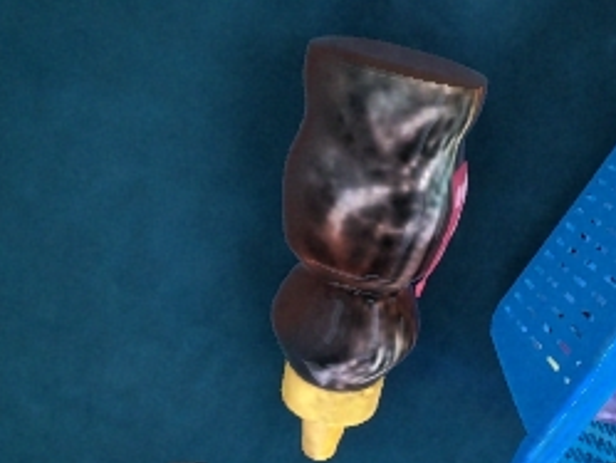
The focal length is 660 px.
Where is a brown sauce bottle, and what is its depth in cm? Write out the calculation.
Pixel: (362, 194)
Edge pixels: (331, 390), (401, 47)
Span in the image = √((401 - 331)² + (390 - 47)²) = 350 px
Physical span ≈ 11.4 cm
Depth = focal length × physical span / span in the image = 660 × 11.4 / 350 = 21.5 cm
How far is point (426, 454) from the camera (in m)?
0.349
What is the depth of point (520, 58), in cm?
26.1
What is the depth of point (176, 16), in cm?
21.0
